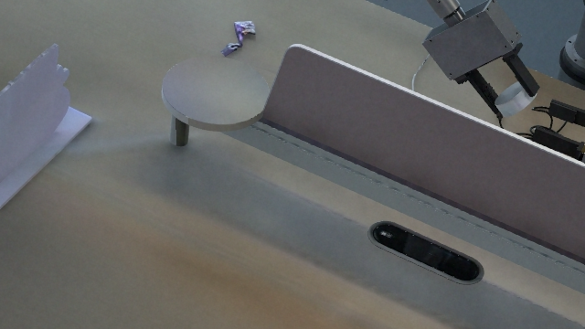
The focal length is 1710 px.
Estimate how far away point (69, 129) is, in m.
3.057
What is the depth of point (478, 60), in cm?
284.3
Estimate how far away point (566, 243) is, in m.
2.785
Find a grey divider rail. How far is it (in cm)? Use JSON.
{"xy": [570, 270], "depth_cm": 279.4}
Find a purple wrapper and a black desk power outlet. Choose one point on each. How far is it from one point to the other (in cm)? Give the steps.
Purple wrapper: at (245, 26), depth ≈ 334.9 cm
Black desk power outlet: at (417, 254), depth ≈ 293.8 cm
Gap in the image plane ≈ 52.5 cm
Depth gap = 334.9 − 293.8 = 41.1 cm
Total distance = √(gap in the image plane² + depth gap²) = √(52.5² + 41.1²) = 66.7 cm
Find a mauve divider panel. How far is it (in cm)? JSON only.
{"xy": [329, 111], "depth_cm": 286.7}
